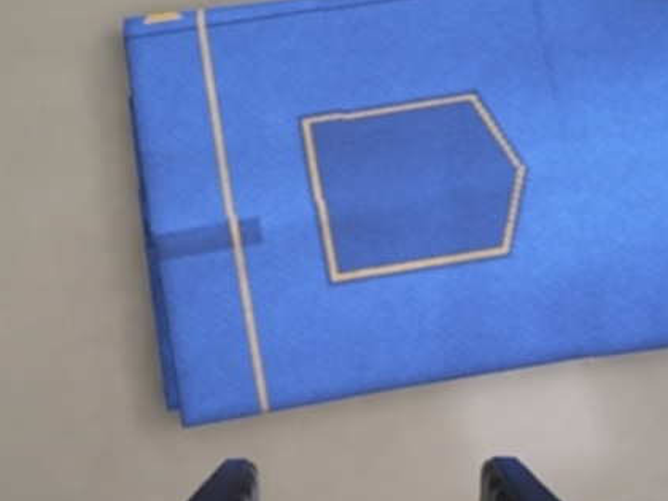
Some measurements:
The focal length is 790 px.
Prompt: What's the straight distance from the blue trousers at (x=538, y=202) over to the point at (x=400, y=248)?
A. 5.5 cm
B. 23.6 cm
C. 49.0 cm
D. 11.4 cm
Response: A.

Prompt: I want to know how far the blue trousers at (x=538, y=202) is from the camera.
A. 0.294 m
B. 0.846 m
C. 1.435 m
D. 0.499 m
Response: A.

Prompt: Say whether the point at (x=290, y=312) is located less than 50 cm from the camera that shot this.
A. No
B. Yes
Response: B.

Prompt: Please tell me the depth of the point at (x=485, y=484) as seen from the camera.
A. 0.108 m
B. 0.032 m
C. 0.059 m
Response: A.

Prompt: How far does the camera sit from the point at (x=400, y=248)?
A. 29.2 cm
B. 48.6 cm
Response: A.

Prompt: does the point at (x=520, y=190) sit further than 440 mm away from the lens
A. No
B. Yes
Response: A.

